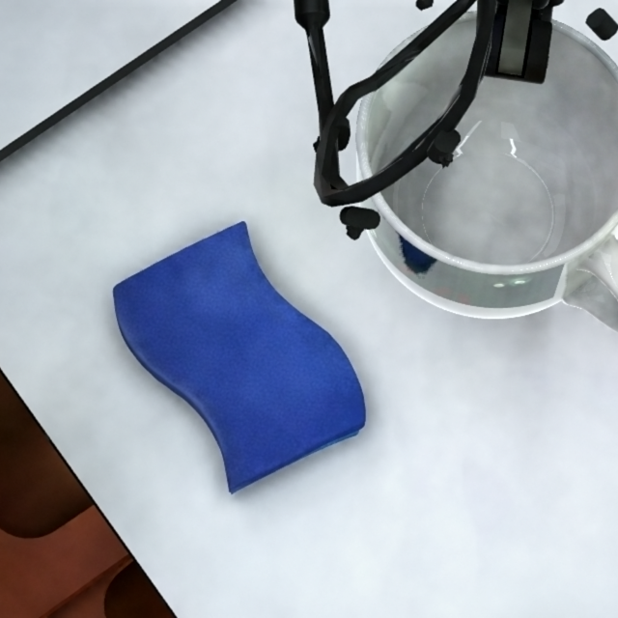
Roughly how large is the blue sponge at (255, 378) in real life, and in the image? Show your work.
True span ≈ 11.4 cm
Endpoints: (169, 255), (309, 454)
Apparent span = sqrt((309 - 169)^2 + (454 - 255)^2) = 243 px
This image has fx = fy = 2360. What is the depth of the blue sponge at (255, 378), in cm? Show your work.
Distance = focal length * true span / apparent span = 2360 * 11.4 / 243 = 110.7 cm
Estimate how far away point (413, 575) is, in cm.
103.9
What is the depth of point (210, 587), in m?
1.031
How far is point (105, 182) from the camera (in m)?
1.101
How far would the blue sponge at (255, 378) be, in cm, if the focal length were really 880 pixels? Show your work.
Distance = focal length * true span / apparent span = 880 * 11.4 / 243 = 41.3 cm
